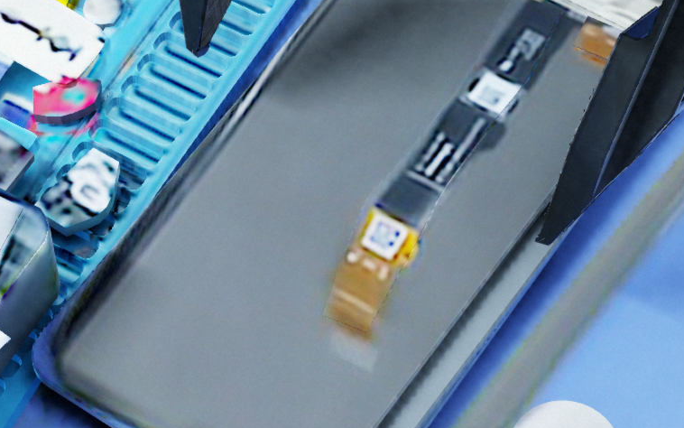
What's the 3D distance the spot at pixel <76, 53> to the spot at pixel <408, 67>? about 7.5 cm
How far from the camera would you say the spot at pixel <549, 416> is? about 34.4 cm
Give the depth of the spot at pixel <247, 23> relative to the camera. about 58.7 cm
